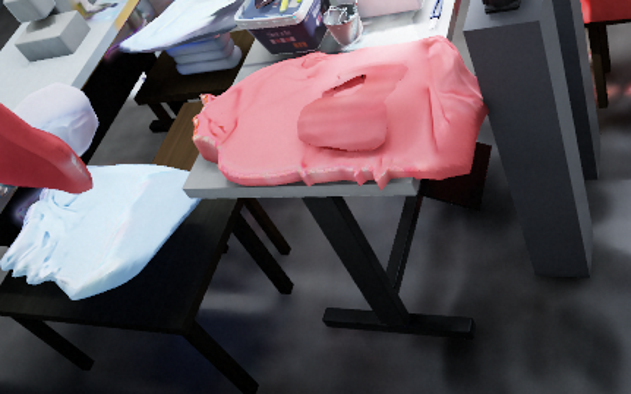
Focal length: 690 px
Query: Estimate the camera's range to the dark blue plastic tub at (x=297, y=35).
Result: 1.66 m
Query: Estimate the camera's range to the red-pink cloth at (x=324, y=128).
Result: 1.41 m
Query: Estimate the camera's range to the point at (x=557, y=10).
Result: 1.63 m
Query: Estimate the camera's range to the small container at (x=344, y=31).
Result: 1.62 m
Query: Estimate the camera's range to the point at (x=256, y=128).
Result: 1.50 m
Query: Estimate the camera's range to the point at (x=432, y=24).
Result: 1.57 m
